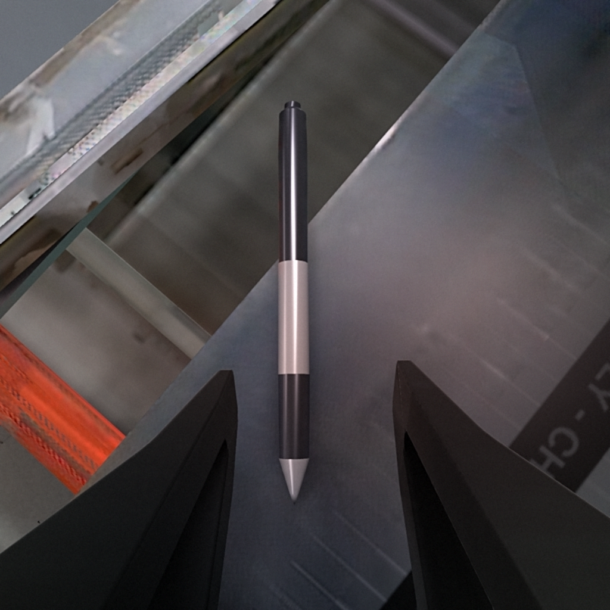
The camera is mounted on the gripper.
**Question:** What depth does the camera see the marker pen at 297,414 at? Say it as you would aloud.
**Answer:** one hundred seventy-four millimetres

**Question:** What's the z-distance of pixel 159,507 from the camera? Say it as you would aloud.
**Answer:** sixty-six millimetres

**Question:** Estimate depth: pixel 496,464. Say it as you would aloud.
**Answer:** seventy millimetres

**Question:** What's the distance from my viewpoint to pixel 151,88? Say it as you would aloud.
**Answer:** one hundred ninety-three millimetres

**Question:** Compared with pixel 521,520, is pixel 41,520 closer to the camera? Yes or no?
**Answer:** no

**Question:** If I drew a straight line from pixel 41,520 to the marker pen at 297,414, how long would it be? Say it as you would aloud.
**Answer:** six hundred sixty millimetres

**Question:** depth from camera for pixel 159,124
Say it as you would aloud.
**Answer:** one hundred ninety millimetres

